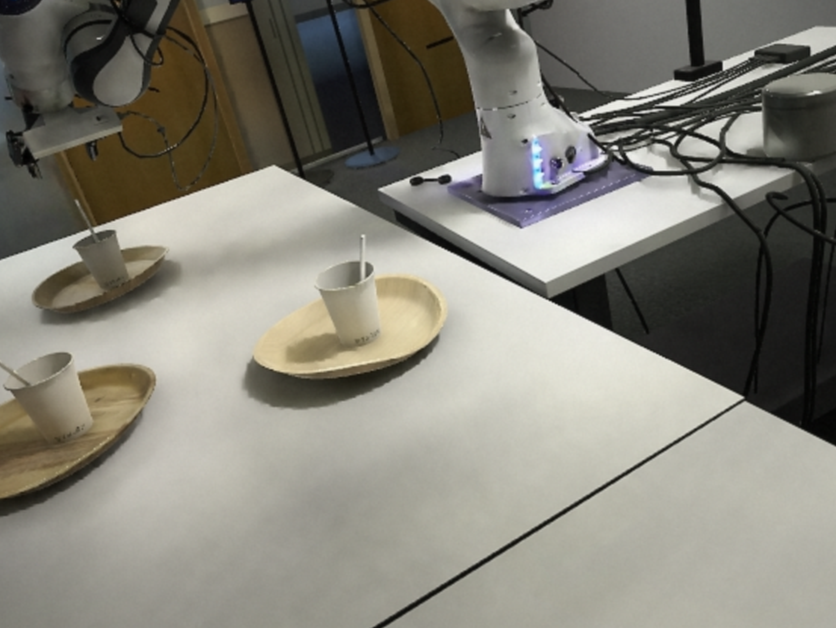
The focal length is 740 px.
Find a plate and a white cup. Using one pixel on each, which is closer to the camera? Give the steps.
Plate: pixel (139, 264), depth ≈ 143.3 cm
White cup: pixel (49, 413), depth ≈ 85.2 cm
Depths: 85.2 < 143.3
Closer: white cup
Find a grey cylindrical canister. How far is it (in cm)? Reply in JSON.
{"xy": [808, 130], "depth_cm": 106.3}
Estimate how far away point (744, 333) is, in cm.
167.3
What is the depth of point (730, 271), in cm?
239.2
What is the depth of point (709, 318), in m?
1.760
